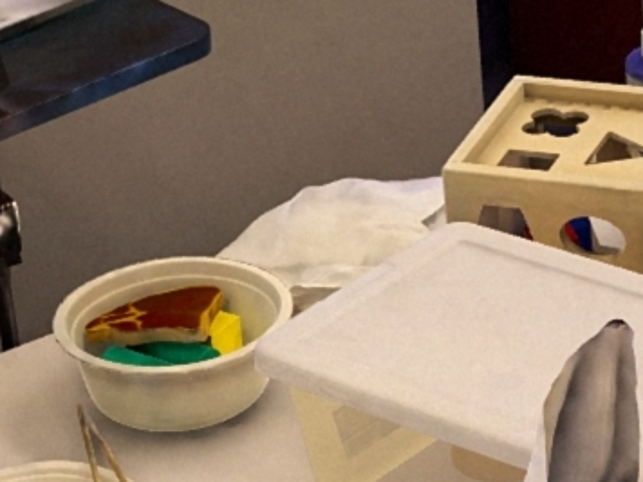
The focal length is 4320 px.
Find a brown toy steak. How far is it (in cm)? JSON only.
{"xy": [149, 320], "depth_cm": 278.8}
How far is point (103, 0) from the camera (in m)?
3.01
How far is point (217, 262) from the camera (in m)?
2.82
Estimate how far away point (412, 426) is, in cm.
251.1
